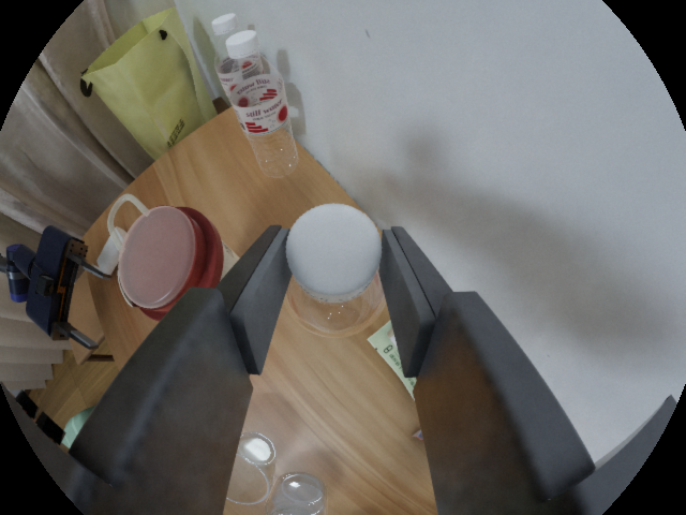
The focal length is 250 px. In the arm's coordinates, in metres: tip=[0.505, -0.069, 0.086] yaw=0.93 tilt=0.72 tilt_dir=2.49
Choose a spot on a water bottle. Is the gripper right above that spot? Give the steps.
Water bottle: at (272, 134)
Going straight down, the gripper lands at: (336, 274)
Error right in the picture ≈ -0.079 m
Error up in the picture ≈ 0.182 m
Picture right, in the arm's axes = (cos(yaw), sin(yaw)) = (cos(0.93), sin(0.93)) = (0.598, 0.802)
Picture up, in the arm's axes = (-sin(yaw), cos(yaw)) = (-0.802, 0.598)
Move = error right × picture right + error up × picture up = -0.079 × (0.598, 0.802) + 0.182 × (-0.802, 0.598) = (-0.193, 0.045) m
New position = tip + move = (0.505, -0.069) + (-0.193, 0.045) = (0.312, -0.024) m
Distance to move = √((-0.193)² + 0.045²) = 0.198 m
Lined up (within 0.02 m)? 0.198 ≥ 0.02, so no
